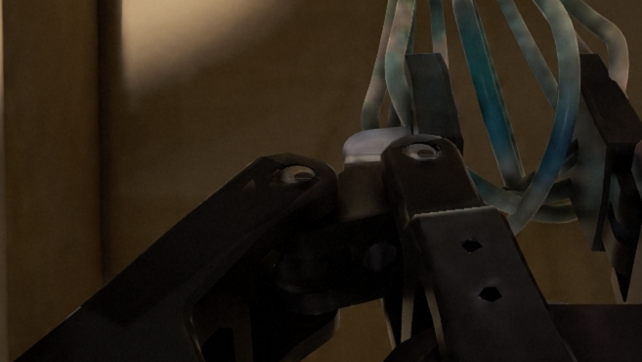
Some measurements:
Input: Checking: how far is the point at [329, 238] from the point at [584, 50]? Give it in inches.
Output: 3.3 in.
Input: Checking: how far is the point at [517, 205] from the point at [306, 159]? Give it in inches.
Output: 1.9 in.
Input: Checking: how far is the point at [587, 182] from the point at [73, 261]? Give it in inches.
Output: 7.0 in.
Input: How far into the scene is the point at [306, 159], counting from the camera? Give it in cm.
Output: 12.6 cm.
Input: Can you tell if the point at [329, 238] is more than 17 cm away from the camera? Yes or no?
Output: No.
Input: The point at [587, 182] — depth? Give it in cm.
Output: 14.8 cm.
